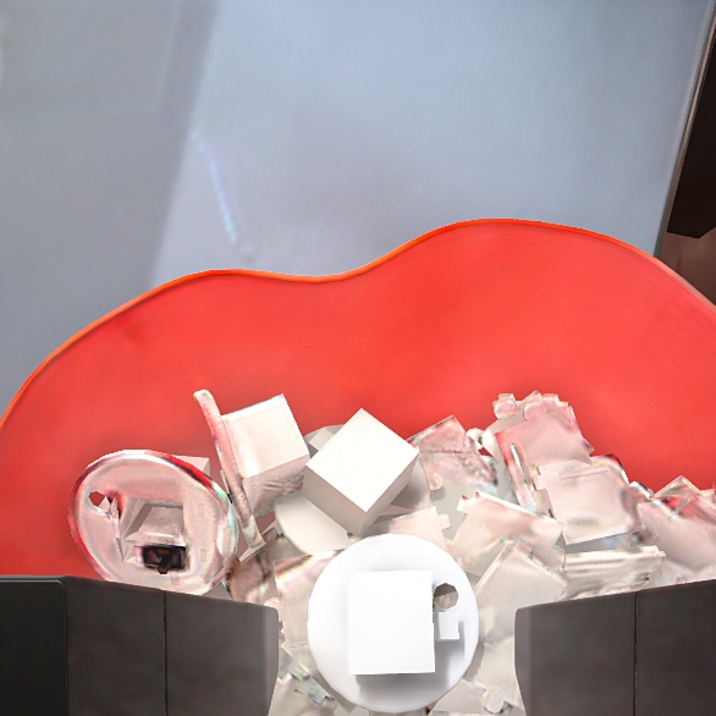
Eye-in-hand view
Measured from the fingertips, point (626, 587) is 6 cm away.
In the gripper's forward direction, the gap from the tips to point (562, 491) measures 3 cm.
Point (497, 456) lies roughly 5 cm from the fingertips.
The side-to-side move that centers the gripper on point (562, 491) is 3 cm to the right.
